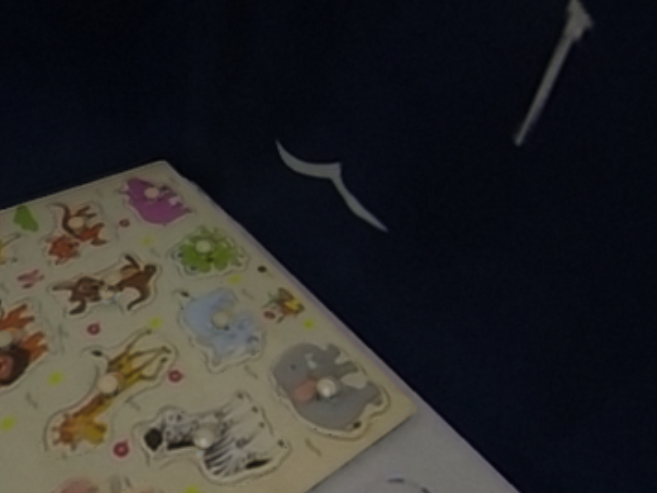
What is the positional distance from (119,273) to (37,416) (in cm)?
11.7

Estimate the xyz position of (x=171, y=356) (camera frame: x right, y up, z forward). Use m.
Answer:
(-0.100, -0.068, 0.375)

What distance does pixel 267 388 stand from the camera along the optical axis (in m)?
0.373

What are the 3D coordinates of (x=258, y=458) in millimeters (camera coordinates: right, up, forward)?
(-41, -115, 339)

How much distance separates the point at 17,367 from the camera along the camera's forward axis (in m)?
0.346

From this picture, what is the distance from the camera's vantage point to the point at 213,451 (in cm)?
33.6

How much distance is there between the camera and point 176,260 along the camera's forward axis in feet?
1.429

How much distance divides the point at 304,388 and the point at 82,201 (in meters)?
0.231

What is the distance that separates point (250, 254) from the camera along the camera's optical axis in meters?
0.455

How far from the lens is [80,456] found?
317 mm

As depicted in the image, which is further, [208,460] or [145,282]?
[145,282]

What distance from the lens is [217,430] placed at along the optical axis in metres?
0.346

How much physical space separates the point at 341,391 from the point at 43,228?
0.245 m

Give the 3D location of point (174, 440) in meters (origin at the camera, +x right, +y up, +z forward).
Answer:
(-0.087, -0.106, 0.336)

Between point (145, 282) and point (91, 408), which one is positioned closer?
point (91, 408)

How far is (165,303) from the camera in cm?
40.5

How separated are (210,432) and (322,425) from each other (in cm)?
6.7

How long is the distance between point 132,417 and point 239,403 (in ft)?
0.203

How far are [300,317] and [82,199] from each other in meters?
0.199

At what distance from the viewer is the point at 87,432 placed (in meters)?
0.327
